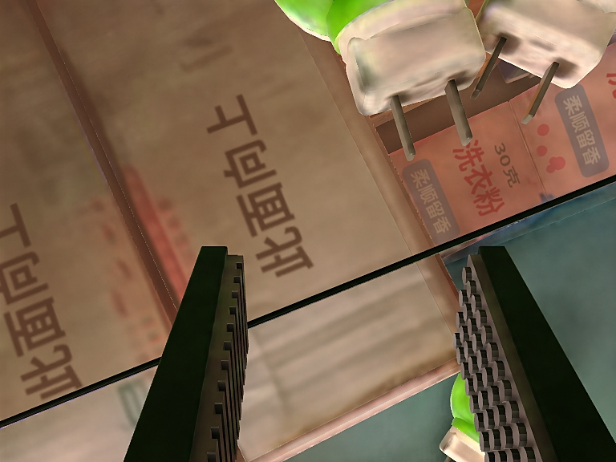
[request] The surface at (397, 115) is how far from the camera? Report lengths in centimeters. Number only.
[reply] 14.9
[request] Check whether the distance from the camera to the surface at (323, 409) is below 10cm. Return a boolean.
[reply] False
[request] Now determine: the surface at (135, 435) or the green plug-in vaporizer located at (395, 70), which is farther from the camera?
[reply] green plug-in vaporizer located at (395, 70)
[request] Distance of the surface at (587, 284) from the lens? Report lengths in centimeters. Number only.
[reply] 43.8
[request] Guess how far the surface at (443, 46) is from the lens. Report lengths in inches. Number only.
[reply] 5.7
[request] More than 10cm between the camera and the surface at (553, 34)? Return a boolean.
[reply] True
